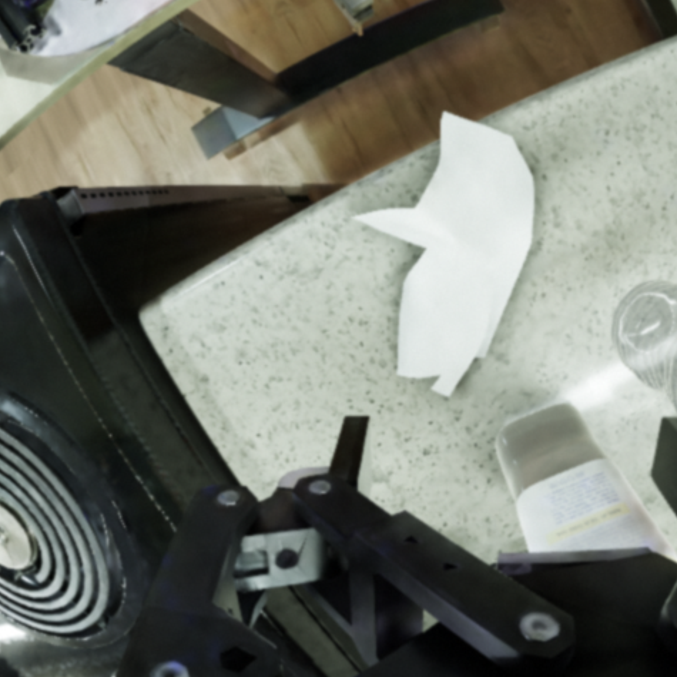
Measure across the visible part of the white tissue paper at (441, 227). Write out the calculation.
Real size ~ 12.8 cm
Edges: (399, 332), (484, 125)
Size in the image = sqrt((484 - 399)**2 + (332 - 125)**2) = 224 px
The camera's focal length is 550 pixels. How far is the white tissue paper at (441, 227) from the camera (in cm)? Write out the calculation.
Distance = focal length * real size / size in the image = 550 * 12.8 / 224 = 31.4 cm
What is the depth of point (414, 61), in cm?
106.6
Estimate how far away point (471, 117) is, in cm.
109.3
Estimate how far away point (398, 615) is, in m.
0.095
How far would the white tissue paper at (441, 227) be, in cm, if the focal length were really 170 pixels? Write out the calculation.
Distance = focal length * real size / size in the image = 170 * 12.8 / 224 = 9.7 cm
